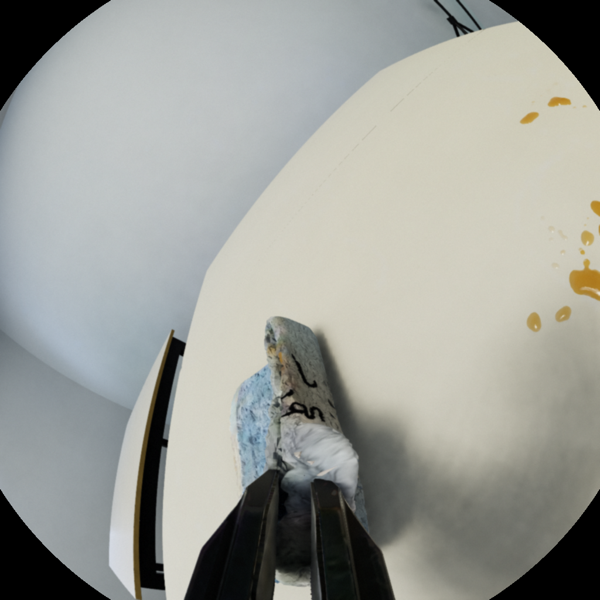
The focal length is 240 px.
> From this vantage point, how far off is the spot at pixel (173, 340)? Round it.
Approximately 112 centimeters
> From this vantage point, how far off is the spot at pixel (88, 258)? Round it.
Approximately 117 centimeters
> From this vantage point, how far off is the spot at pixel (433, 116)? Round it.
Approximately 21 centimeters
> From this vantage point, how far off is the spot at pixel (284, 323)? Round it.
Approximately 16 centimeters
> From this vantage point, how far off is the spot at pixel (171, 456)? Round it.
Approximately 33 centimeters
